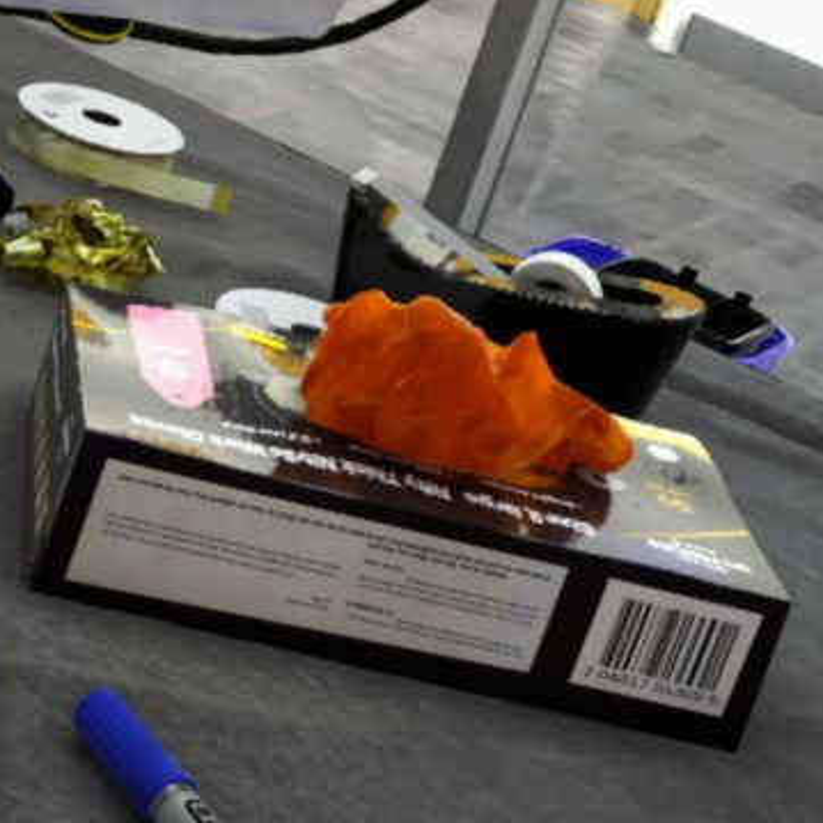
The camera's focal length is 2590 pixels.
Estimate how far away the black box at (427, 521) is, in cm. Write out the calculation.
Real size ≈ 25.7 cm
Edge pixels: (25, 428), (790, 605)
Size in the image = √((790 - 25)² + (605 - 428)²) = 785 px
Distance from the camera = focal length · real size / size in the image = 2590 · 25.7 / 785 = 84.8 cm
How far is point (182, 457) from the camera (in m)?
0.81
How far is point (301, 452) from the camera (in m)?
0.83
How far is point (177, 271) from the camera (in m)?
1.14
